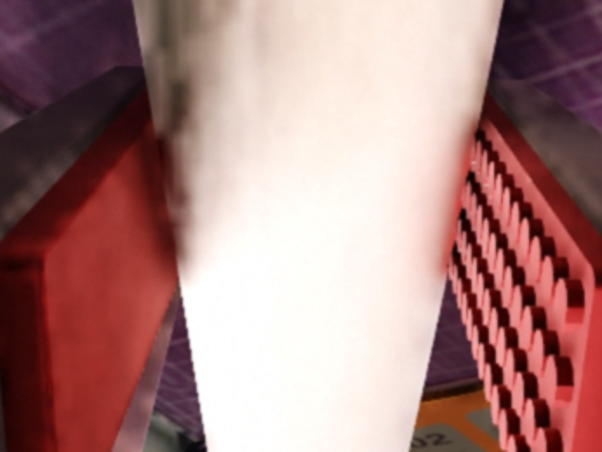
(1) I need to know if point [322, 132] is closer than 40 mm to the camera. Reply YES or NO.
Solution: NO
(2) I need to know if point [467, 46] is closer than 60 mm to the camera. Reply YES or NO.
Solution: NO
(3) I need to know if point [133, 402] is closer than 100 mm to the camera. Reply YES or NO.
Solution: NO
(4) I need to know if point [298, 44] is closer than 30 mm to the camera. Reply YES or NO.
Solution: NO
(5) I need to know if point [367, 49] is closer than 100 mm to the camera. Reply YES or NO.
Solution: YES
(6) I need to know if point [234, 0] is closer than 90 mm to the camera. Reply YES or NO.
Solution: YES
